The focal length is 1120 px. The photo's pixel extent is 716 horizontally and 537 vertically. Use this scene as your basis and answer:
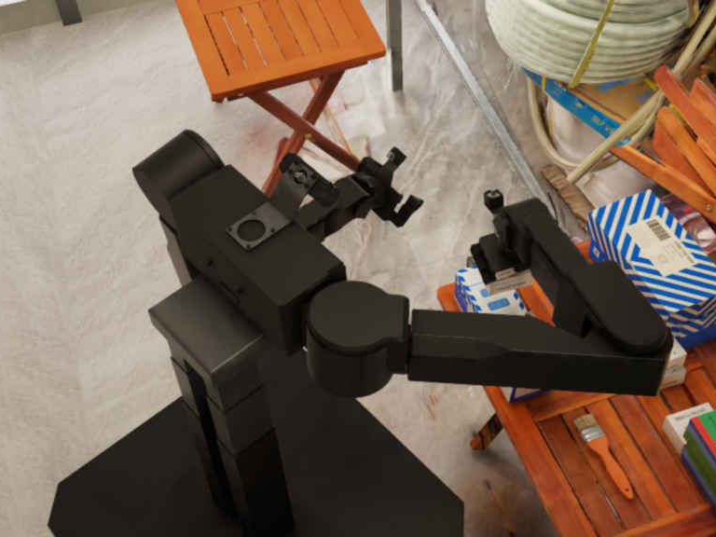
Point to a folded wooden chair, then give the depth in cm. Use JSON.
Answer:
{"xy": [713, 118], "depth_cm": 212.7}

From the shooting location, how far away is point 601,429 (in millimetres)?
1846

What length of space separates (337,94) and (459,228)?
23.45 inches

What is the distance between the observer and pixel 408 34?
326.7 cm

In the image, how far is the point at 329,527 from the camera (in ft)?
6.673

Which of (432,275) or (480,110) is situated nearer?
(432,275)

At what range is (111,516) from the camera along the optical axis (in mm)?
2066

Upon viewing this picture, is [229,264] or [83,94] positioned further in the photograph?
[83,94]

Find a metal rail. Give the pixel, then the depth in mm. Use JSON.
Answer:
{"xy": [458, 64], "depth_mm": 3155}

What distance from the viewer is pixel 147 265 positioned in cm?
276.5

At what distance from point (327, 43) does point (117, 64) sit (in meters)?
0.979

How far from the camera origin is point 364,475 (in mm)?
2097

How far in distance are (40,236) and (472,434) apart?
4.015 feet

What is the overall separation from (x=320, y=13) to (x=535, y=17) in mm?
490

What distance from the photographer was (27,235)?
284.7cm

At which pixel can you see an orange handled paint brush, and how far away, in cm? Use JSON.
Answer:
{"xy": [585, 424], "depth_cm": 184.1}

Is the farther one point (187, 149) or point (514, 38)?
point (514, 38)

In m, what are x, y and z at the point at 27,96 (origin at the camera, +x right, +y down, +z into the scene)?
(-0.950, -0.494, 3.181)

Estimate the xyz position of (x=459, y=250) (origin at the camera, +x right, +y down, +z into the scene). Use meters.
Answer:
(0.248, -0.045, 2.748)

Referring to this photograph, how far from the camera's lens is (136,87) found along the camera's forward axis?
10.441ft
